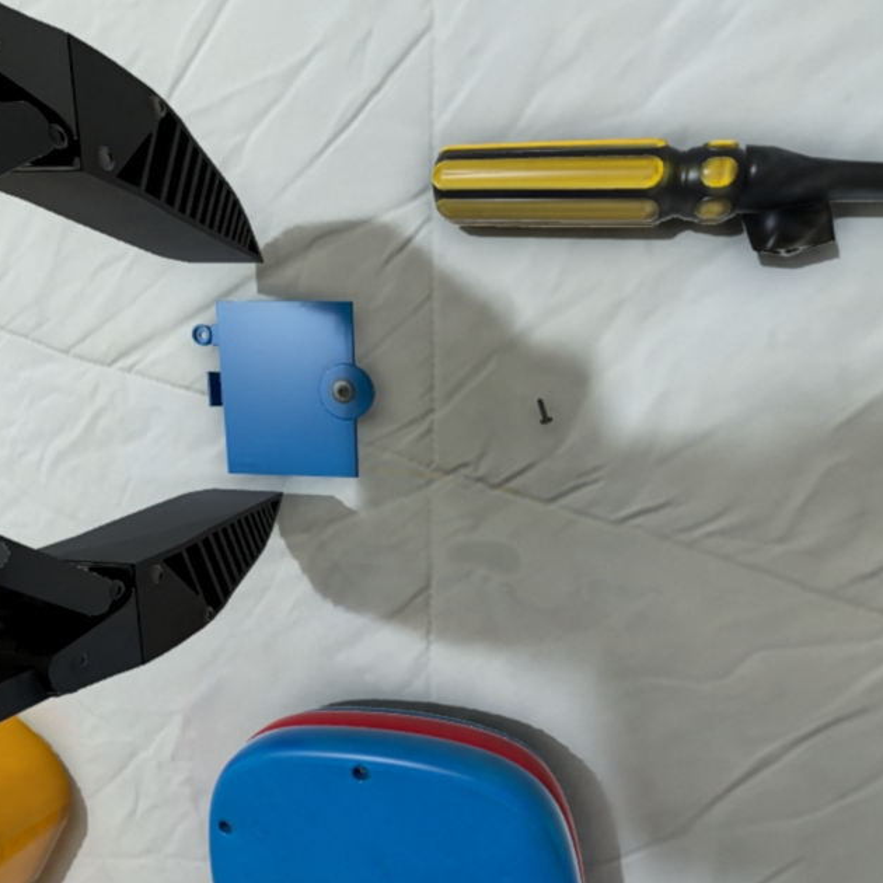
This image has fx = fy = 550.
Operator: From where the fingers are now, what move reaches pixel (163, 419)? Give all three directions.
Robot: left 4.3 centimeters, then down 1.4 centimeters, then forward 1.8 centimeters
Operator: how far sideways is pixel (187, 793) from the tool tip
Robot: left 5.2 centimeters
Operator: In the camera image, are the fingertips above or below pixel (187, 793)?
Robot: above
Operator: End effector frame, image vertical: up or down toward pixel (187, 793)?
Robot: down
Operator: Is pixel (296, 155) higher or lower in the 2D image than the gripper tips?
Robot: higher
